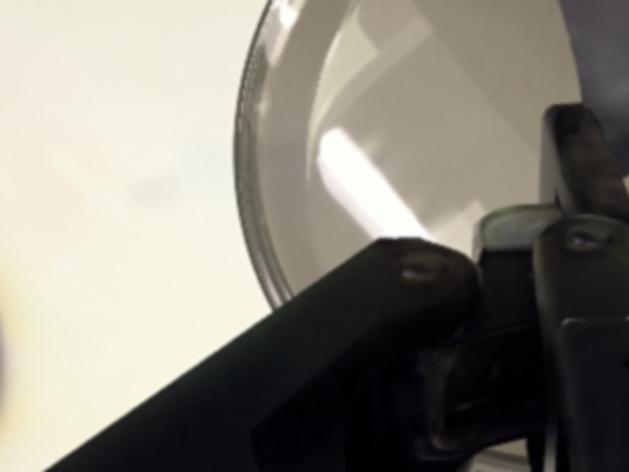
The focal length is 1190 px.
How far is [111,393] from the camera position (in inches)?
13.84

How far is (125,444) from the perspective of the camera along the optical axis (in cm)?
9.8

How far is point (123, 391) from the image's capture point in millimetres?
352

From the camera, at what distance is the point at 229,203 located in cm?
33.3

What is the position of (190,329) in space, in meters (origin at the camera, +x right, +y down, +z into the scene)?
(-0.035, 0.027, 0.346)

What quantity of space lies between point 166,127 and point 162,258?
3.8 centimetres

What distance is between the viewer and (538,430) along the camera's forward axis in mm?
128

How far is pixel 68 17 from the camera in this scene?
315mm

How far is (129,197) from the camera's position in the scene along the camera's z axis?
332 millimetres

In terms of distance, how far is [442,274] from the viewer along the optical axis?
0.12 meters

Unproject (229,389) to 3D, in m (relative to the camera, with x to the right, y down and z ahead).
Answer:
(-0.007, 0.013, 0.104)

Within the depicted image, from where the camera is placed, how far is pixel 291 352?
0.11 meters

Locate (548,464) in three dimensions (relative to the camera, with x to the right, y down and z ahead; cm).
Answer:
(2.2, 2.2, 11.1)
